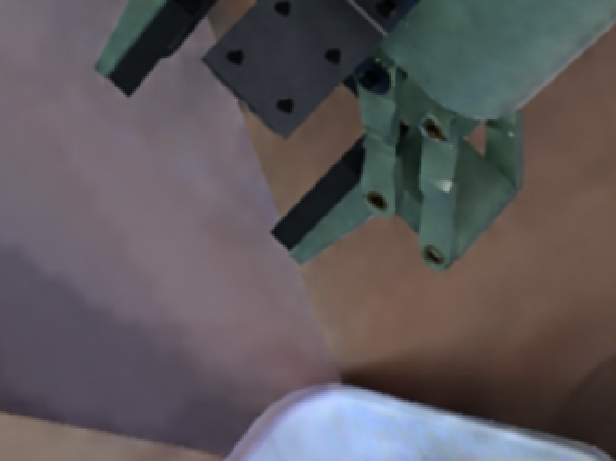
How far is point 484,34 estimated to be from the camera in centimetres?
79.9

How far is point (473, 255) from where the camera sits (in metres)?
1.052

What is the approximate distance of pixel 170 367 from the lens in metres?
1.199

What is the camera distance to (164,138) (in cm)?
105.7

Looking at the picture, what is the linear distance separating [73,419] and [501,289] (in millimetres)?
344

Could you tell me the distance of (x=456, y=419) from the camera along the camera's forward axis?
3.306 feet

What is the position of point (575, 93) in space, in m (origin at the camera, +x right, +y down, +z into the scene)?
(0.080, -0.041, 1.047)

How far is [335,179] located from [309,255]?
0.116 ft

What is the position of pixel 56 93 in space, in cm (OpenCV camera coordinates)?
(-8.0, -4.4, 112.6)

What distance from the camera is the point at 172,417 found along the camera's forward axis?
123.7cm

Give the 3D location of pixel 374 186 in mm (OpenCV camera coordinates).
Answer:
(17, -11, 874)

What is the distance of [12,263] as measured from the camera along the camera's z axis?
130.3 centimetres

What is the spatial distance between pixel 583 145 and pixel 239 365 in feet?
0.469

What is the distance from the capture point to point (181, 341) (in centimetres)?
116.8

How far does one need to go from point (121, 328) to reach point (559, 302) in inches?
7.98

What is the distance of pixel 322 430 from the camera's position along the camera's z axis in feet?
3.387
